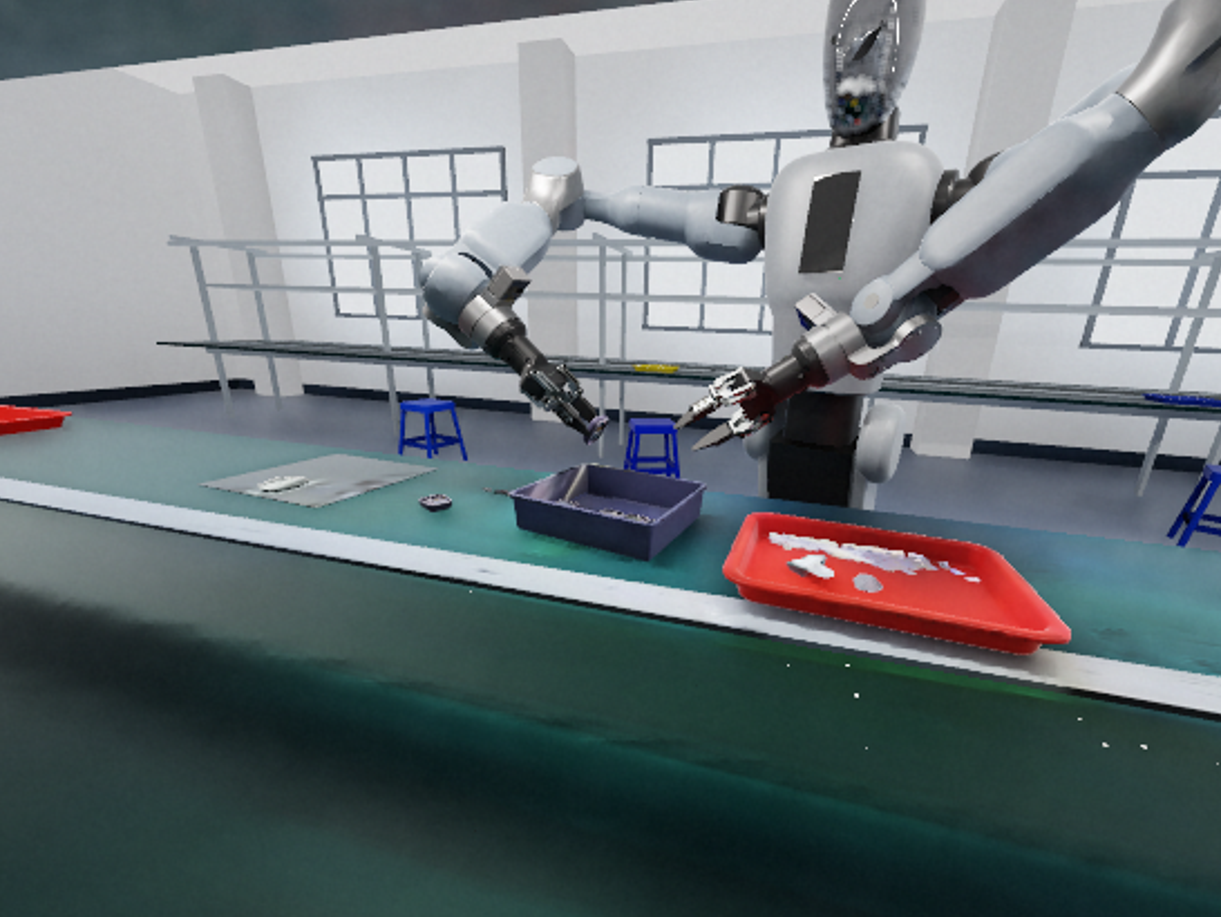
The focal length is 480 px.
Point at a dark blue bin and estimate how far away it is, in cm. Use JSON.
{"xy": [540, 506], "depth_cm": 65.4}
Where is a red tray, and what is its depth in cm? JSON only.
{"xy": [1009, 629], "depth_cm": 42.2}
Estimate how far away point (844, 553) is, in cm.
64.4
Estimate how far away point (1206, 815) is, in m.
0.305
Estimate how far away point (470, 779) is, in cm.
30.8
